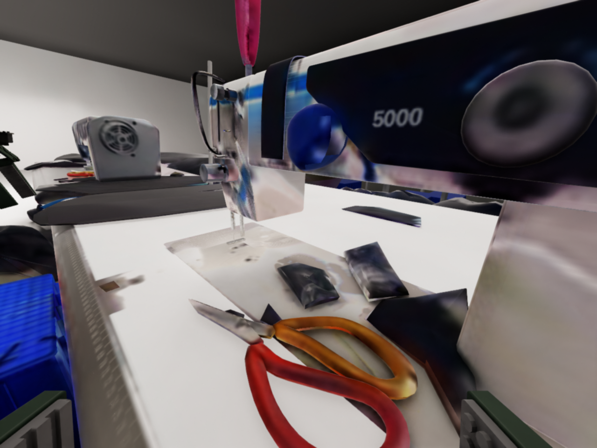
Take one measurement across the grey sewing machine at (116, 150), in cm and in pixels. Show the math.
Actual size ≈ 21.1 cm
Endpoints: (115, 115), (117, 181)
Apparent size = √((117 - 115)² + (181 - 115)²) = 66 px
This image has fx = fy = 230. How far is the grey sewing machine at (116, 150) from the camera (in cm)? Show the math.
Depth = focal length · actual size / apparent size = 230 · 21.1 / 66 = 73.5 cm
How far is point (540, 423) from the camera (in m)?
0.133
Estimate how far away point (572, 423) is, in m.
0.123
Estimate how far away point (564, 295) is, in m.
0.116
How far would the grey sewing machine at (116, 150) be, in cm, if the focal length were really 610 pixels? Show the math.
Depth = focal length · actual size / apparent size = 610 · 21.1 / 66 = 195.0 cm
